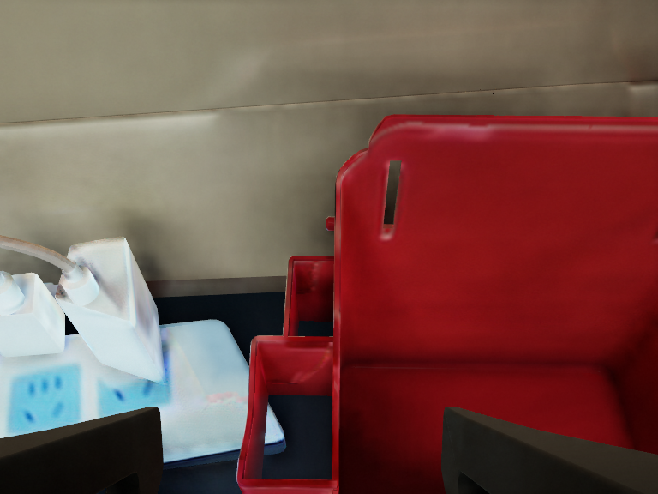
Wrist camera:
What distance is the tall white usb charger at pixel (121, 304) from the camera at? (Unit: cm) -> ~24.0cm.
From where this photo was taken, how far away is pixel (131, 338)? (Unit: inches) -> ~9.8in.
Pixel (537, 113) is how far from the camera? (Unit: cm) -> ~26.2cm.
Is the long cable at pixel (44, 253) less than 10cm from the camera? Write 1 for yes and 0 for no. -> 0
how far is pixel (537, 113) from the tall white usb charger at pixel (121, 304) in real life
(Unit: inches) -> ~7.9in.
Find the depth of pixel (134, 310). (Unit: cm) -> ~24.5cm.
